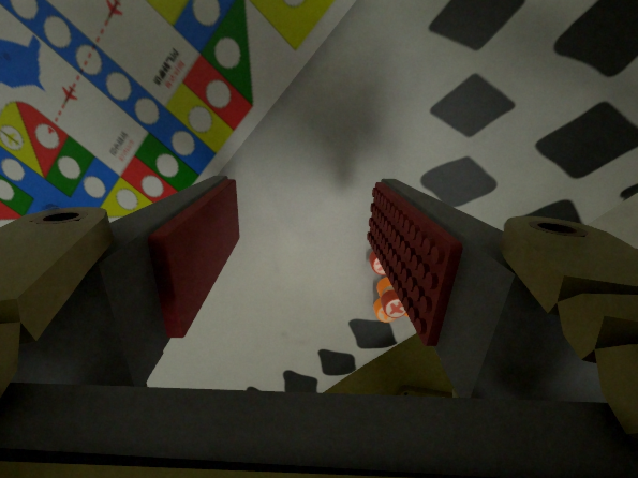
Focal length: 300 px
[INFO] measured fingertip distance to point column 249, row 69: 6.6cm
[INFO] hand lateral shift for point column 94, row 68: 8.7cm to the left
[INFO] L/R of point column 176, row 115 w.r.t. gripper: Left
[INFO] in-hand camera vertical offset from the gripper axis to point column 94, row 68: 4.9cm up
[INFO] jaw tips to point column 94, row 68 forward along the gripper's axis: 4.0cm
[INFO] vertical aim offset for point column 176, row 115, gripper frame: 3.1cm up
